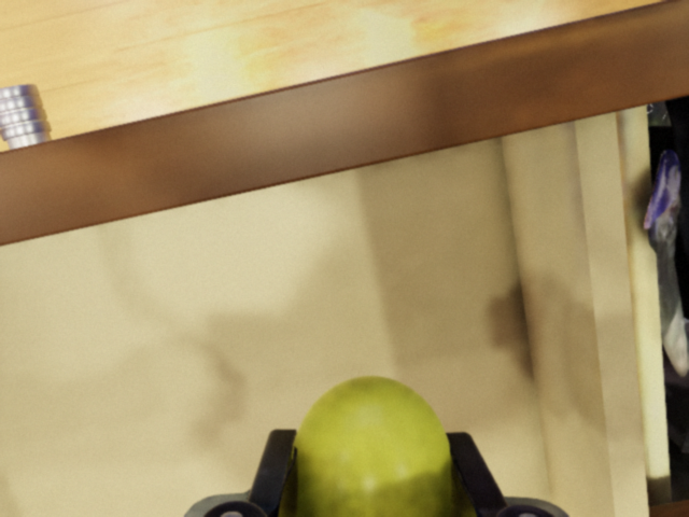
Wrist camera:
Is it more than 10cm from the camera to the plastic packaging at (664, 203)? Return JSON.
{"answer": true}

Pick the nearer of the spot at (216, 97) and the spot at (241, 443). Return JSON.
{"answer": "spot at (241, 443)"}

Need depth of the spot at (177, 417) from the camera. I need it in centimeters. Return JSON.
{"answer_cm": 23.7}

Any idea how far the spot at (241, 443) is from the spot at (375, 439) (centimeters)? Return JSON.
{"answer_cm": 14.1}

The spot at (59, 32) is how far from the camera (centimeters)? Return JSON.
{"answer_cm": 110.0}

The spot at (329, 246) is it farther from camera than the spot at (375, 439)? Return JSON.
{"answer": true}

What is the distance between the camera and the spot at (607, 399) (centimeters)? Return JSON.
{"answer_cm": 15.8}

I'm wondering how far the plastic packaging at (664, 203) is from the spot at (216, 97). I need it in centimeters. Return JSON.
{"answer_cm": 102.3}

